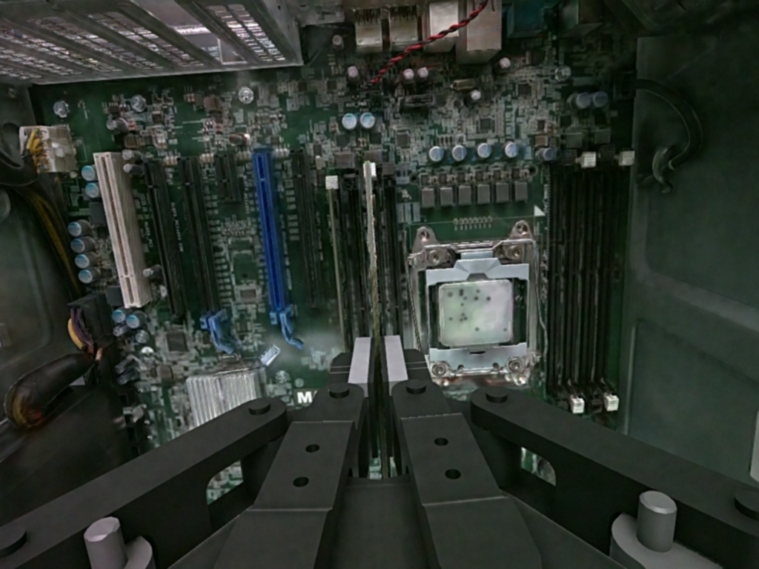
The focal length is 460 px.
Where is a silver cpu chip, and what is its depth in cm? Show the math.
Pixel: (480, 326)
Endpoints: (474, 273), (474, 352)
Apparent span = 352 − 273 = 79 px
Actual span ≈ 4.9 cm
Depth = focal length × actual span ÷ apparent span = 460 × 4.9 ÷ 79 = 28.5 cm
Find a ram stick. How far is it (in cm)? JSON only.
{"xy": [342, 308], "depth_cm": 24.5}
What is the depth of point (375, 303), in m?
0.14
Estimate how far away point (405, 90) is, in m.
0.25
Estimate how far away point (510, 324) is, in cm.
27.4
